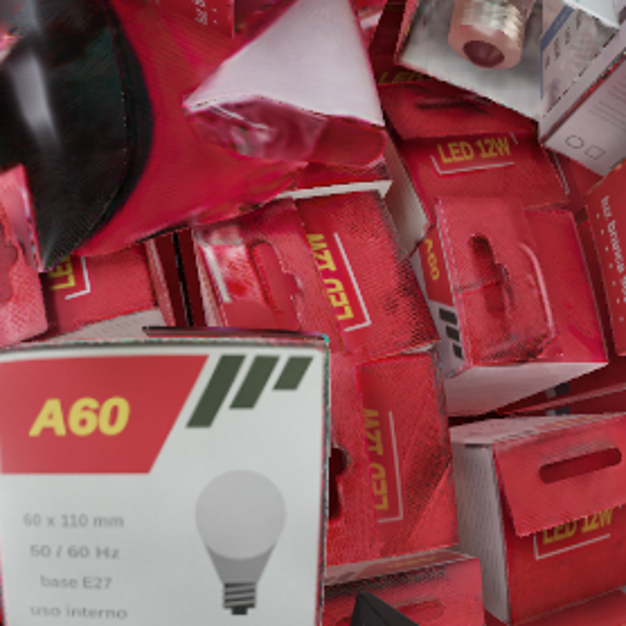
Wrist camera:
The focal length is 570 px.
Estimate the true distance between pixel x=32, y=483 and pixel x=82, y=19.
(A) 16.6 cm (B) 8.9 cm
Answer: A
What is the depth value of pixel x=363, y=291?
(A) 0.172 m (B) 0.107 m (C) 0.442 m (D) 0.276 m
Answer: A
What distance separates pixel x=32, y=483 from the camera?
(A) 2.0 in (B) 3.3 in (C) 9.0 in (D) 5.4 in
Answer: B
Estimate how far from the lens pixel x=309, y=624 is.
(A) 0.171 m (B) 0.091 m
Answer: B
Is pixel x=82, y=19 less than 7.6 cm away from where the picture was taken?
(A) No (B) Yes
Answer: A
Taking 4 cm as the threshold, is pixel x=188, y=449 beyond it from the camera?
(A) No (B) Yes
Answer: B
